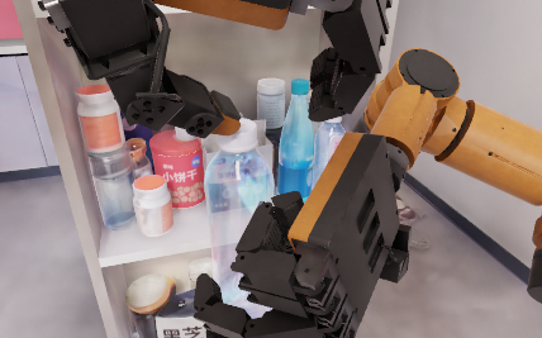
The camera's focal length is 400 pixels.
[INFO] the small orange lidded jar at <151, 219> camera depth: 63.6 cm
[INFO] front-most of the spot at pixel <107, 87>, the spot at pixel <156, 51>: the spot at pixel <156, 51>
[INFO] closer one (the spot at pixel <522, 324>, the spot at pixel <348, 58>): the spot at pixel <348, 58>
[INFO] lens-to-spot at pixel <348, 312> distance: 31.8 cm
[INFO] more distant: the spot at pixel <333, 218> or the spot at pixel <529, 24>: the spot at pixel <529, 24>
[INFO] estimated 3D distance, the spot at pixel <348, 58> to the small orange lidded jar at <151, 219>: 49.2 cm
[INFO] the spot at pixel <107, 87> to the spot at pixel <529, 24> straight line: 172.4 cm
